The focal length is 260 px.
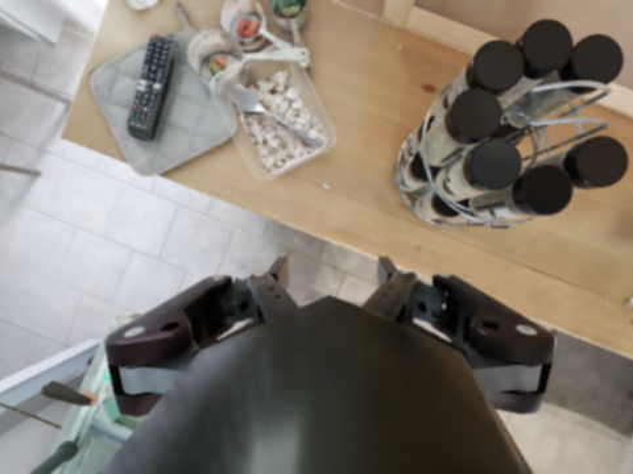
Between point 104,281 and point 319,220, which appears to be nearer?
point 319,220

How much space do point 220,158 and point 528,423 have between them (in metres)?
1.884

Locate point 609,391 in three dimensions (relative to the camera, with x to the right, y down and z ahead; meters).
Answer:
(1.528, 0.802, 1.202)

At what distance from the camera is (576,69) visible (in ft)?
0.654

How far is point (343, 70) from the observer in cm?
44.7

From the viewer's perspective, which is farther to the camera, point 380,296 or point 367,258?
point 367,258

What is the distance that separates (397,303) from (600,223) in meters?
0.573

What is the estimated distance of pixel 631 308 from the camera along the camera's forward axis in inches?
16.12

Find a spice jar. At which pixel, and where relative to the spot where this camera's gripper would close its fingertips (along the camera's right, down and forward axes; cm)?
(451,181), offset (12.5, -8.0, 6.4)

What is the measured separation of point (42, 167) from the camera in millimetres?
1469

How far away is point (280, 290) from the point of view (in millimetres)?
107

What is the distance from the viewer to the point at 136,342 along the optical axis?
8.3 cm

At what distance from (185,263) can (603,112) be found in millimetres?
1591

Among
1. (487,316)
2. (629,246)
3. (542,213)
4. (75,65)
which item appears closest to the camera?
(487,316)

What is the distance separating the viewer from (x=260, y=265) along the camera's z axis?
137.2 centimetres

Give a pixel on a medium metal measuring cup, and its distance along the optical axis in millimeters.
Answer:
(231, 9), 446 millimeters

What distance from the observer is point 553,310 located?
0.423 meters

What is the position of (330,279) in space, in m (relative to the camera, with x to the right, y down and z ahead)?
(0.086, 0.223, 1.338)

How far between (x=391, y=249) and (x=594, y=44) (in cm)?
32.7
